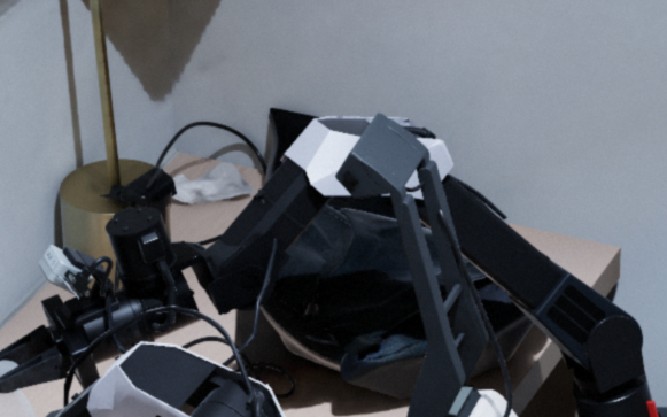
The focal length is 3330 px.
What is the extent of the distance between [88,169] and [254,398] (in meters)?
0.972

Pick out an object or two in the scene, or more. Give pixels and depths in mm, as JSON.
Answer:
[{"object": "white crumpled tissue", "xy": [225, 184], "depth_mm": 3829}]

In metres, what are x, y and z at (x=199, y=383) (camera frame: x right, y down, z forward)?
(-0.111, 0.145, 2.757)

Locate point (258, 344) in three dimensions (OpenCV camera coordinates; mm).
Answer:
(-80, 145, 3555)

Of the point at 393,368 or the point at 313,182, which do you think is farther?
the point at 393,368

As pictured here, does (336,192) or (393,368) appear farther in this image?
(393,368)

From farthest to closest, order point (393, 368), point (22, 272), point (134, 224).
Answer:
point (22, 272) > point (393, 368) > point (134, 224)

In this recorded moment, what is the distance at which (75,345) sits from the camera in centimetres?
312.3

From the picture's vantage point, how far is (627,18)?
11.731 ft

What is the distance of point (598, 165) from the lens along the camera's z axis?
3680mm

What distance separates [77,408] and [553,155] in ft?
3.392

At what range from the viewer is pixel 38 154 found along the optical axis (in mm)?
3600

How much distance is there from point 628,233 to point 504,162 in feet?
0.526

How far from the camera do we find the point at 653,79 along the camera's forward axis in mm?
3597

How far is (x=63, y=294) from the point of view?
3.647 m

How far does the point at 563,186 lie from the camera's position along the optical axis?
371.3 centimetres

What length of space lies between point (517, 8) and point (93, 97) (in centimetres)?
48.1

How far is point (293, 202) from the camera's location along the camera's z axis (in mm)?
3180
